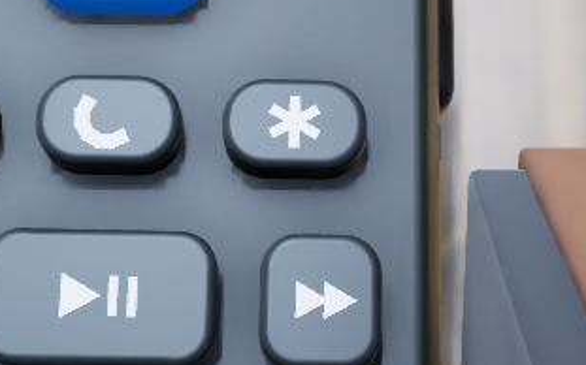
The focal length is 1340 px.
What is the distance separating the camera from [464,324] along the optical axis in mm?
78

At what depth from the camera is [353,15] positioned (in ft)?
0.273

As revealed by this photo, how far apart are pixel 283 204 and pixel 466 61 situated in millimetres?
42

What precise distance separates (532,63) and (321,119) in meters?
0.043

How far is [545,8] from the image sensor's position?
11.8 cm

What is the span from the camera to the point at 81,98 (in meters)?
0.079

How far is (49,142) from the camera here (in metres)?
0.078

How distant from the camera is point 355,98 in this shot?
0.079 m

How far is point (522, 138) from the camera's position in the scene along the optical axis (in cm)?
11.5

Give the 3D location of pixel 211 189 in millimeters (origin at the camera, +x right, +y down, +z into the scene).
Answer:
(-5, 0, 80)

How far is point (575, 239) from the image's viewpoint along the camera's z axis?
2.47 inches

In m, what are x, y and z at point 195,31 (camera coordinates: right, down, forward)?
(-0.006, -0.009, 0.083)

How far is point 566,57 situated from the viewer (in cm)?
11.7

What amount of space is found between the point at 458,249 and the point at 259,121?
0.127 feet

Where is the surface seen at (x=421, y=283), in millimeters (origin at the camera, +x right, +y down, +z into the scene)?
(8, 6, 79)

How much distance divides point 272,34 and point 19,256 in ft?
0.068
